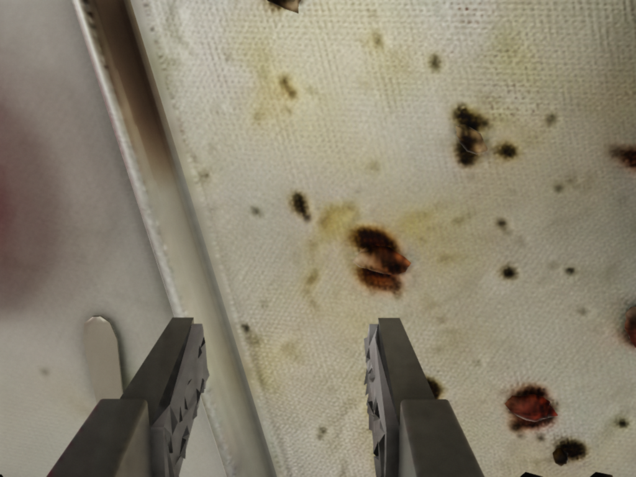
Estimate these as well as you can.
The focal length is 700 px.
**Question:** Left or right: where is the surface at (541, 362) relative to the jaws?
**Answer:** right

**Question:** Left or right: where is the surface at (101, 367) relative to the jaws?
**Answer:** left

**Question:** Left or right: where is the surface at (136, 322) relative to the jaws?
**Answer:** left

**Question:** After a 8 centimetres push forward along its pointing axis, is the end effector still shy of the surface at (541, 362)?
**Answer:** Yep

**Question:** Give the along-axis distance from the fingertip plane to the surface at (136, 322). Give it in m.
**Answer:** 0.153

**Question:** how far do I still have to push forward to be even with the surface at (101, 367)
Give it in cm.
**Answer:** 15.0

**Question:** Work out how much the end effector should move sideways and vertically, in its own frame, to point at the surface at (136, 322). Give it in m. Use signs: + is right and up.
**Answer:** -0.074, -0.064

